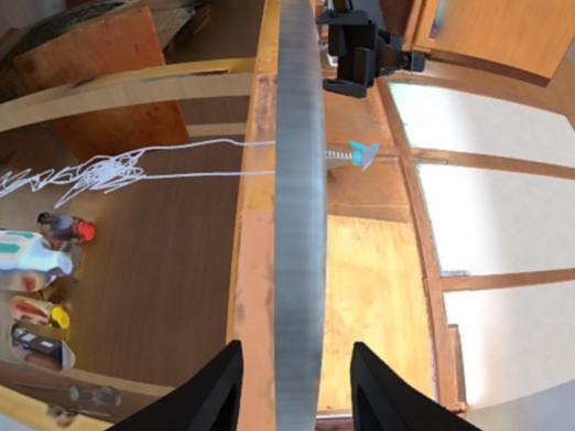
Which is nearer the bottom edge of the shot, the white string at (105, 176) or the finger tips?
the finger tips
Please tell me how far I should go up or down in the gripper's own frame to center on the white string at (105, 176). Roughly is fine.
up 4 centimetres
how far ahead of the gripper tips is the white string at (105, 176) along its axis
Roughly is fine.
11 centimetres
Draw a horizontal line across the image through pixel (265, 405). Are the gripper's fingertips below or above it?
above
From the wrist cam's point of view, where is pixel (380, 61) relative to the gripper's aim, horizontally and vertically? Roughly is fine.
right 12 centimetres; up 15 centimetres
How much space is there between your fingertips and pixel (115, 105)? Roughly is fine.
35 centimetres
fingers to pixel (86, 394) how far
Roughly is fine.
15 centimetres
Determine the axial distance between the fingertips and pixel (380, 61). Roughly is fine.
37 centimetres
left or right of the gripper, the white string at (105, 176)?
left
